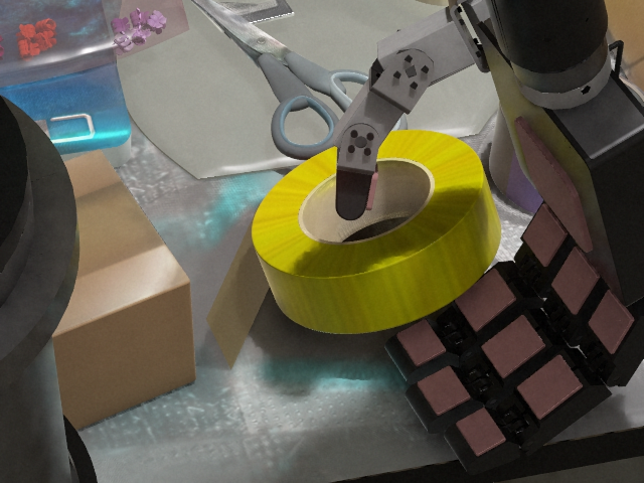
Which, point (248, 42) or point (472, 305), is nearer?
point (472, 305)

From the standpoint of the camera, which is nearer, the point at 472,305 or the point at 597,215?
the point at 597,215

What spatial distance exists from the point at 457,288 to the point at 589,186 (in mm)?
189

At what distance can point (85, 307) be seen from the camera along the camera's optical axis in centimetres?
111.7

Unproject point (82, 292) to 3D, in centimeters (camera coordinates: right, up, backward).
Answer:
(-12.6, -2.7, -112.4)

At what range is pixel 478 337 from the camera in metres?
1.173

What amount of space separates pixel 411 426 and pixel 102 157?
0.227 m

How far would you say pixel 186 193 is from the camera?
50.85 inches

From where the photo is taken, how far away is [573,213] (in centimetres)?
104.7

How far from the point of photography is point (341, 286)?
1.153m

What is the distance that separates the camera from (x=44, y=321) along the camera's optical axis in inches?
27.41

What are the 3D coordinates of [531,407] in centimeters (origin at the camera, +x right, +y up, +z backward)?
(11.1, -8.7, -113.1)

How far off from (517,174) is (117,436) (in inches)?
11.42

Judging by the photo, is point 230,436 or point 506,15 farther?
point 230,436

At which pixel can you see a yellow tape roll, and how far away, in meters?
(449,259), 1.158 meters

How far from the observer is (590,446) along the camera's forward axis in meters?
1.174

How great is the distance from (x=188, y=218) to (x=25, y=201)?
578 millimetres

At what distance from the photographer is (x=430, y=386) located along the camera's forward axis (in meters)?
1.155
